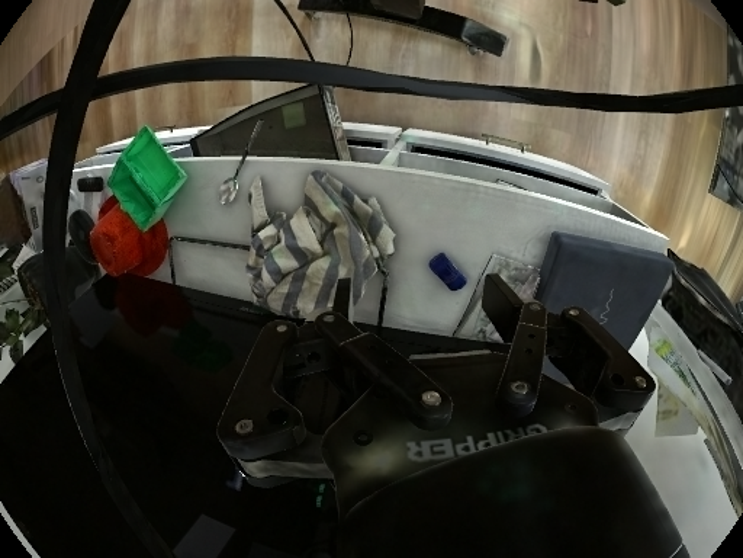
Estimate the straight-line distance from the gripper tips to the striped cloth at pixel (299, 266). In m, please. 0.303 m
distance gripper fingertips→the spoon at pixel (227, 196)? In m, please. 0.425 m
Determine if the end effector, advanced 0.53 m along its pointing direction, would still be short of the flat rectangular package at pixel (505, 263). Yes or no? no
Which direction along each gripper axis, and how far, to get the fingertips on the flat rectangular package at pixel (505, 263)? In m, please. right: 0.189 m; down: 0.092 m; forward: 0.255 m
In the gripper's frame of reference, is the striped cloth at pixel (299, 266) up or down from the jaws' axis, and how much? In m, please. down: 0.096 m
